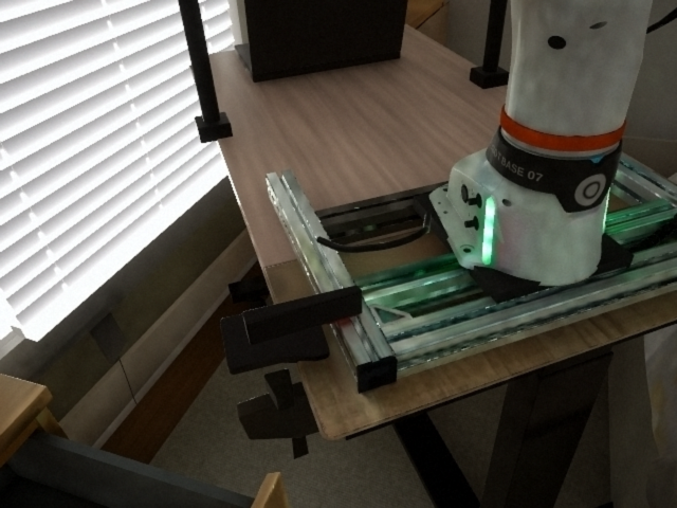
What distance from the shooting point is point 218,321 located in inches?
68.29

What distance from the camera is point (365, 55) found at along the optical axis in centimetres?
124.5

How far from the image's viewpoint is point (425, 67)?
1.231 meters

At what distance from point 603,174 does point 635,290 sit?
17.6 centimetres

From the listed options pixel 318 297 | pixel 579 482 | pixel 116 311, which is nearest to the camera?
pixel 318 297

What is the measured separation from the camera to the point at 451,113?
102.3cm

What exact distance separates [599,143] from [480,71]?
0.700 m

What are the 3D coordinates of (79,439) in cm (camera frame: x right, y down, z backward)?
(-64.0, 45.9, -132.2)

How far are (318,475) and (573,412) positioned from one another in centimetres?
78.5

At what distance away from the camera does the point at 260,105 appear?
3.616 feet

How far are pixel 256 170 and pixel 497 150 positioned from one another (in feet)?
1.496

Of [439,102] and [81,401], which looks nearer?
[439,102]

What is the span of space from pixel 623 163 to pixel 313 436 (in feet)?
3.192

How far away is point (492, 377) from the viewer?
0.530 meters

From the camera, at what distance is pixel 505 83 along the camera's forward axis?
1.119m

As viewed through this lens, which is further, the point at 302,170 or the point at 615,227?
the point at 302,170

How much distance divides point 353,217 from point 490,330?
241 millimetres

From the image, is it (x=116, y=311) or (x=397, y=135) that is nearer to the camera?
(x=397, y=135)

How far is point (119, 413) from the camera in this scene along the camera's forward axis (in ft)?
4.730

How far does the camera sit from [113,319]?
52.24 inches

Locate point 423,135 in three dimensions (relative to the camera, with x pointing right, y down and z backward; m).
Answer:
(0.152, -0.211, -0.955)

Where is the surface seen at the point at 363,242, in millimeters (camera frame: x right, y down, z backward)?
(33, -15, -715)

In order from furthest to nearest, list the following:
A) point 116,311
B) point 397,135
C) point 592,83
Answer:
point 116,311 > point 397,135 > point 592,83
